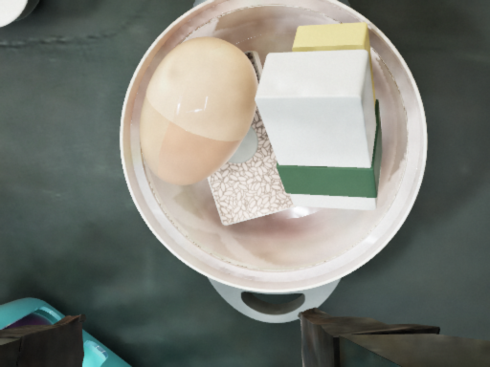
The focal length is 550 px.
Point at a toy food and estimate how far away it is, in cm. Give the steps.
Location: (185, 148)
Edge pixels: (139, 130), (220, 167)
Apparent span = √((220 − 139)² + (167 − 130)²) = 89 px
True span ≈ 3.4 cm
Depth = focal length × true span / apparent span = 550 × 3.4 / 89 = 21.0 cm
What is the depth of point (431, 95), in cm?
24.6
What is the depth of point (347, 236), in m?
0.24
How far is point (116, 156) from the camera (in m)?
0.28
